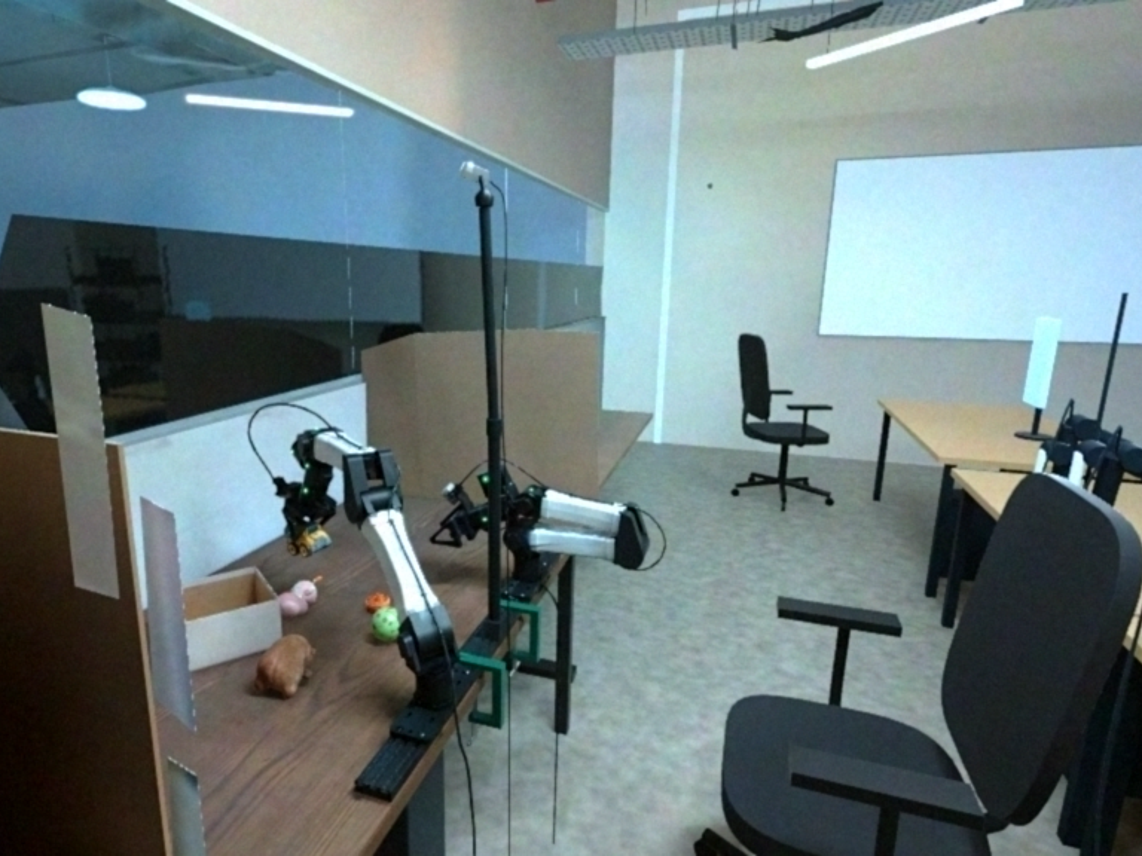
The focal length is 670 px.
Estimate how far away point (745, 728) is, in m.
1.50
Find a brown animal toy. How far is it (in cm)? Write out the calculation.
Position in the image: (292, 648)
Endpoints: (278, 690), (294, 634)
Size in pixels = sqrt((294 - 278)^2 + (690 - 634)^2) = 58 px
True size: about 9.8 cm
Depth = focal length * true size / size in pixels = 670 * 9.8 / 58 = 113.2 cm
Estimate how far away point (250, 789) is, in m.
0.96
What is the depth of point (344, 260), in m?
2.18
